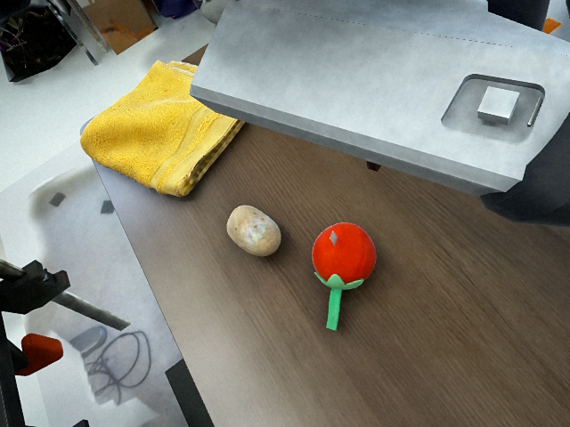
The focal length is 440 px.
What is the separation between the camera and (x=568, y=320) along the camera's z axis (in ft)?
1.01

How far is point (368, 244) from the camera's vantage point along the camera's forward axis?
1.110 feet

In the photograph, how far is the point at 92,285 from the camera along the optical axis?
1330mm

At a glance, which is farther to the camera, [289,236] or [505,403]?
[289,236]

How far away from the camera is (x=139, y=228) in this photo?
46.1 cm

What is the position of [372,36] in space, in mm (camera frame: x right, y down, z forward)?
(26, -53, 130)

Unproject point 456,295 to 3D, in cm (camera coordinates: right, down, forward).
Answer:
(13.2, 6.4, 33.8)

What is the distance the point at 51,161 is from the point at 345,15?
5.913 ft

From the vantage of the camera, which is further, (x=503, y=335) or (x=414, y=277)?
(x=414, y=277)

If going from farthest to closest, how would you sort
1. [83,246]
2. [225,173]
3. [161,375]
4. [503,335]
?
1. [83,246]
2. [161,375]
3. [225,173]
4. [503,335]

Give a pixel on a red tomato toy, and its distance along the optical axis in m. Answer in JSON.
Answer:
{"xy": [353, 246], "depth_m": 0.332}

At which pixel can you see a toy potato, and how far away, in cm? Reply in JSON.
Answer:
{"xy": [250, 220], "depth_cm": 38.2}

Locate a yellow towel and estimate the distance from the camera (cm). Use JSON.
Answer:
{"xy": [148, 153], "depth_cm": 49.1}

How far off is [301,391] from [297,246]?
4.88 inches

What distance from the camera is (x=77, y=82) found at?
1.91 meters

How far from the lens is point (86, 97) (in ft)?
6.03

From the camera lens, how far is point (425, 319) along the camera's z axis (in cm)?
33.6

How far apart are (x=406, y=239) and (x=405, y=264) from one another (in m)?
0.02

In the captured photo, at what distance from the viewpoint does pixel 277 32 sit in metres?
0.14

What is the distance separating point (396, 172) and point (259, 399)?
23.3cm
